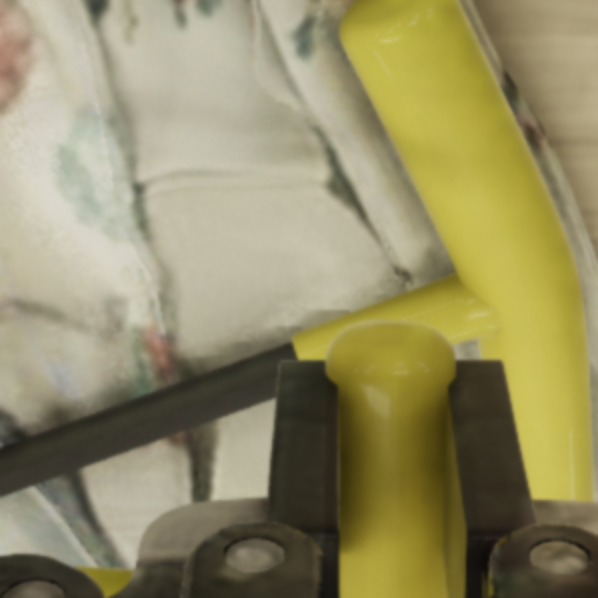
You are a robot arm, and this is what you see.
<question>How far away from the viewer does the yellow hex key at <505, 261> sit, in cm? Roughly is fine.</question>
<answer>around 25 cm</answer>
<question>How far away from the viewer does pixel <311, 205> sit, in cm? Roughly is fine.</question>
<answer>around 25 cm</answer>
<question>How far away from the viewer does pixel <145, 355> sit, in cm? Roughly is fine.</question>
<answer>around 27 cm</answer>
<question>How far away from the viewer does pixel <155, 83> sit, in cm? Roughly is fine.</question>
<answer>around 23 cm</answer>
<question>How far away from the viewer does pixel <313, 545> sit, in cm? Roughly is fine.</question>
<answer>around 13 cm</answer>
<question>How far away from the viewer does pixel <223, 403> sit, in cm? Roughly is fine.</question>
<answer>around 26 cm</answer>
